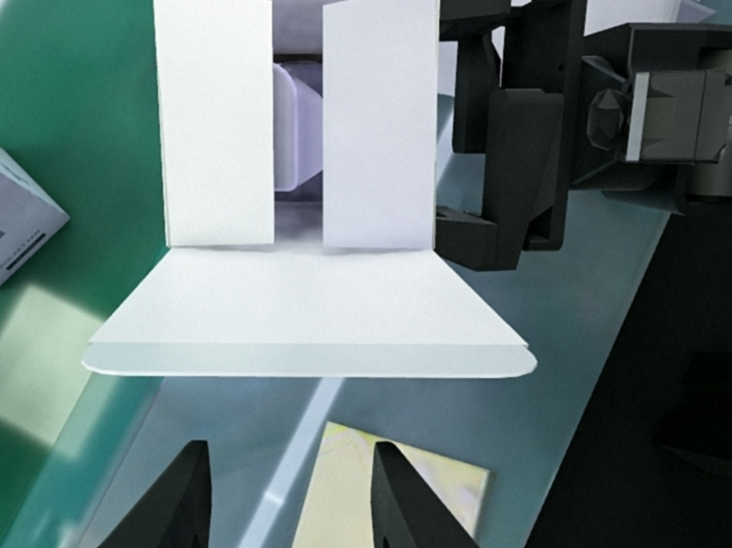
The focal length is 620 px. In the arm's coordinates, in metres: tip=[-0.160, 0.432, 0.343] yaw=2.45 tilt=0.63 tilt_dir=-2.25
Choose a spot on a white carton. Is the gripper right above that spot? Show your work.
White carton: at (305, 301)
Going straight down, the gripper lands at: (296, 387)
Gap right in the picture ≈ 0.002 m
Gap up in the picture ≈ 0.030 m
Picture right, in the arm's axes = (cos(yaw), sin(yaw)) = (cos(2.45), sin(2.45)) = (-0.770, 0.638)
Picture up, in the arm's axes = (-sin(yaw), cos(yaw)) = (-0.638, -0.770)
Move = gap right * picture right + gap up * picture up = 0.002 * (-0.770, 0.638) + 0.030 * (-0.638, -0.770) = (-0.021, -0.022) m
Goal = tip + move = (-0.160, 0.432) + (-0.021, -0.022) = (-0.181, 0.410) m
Distance to move = sqrt((-0.021)^2 + (-0.022)^2) = 0.030 m
Lined up (within 0.02 m)? 0.030 >= 0.02, so no
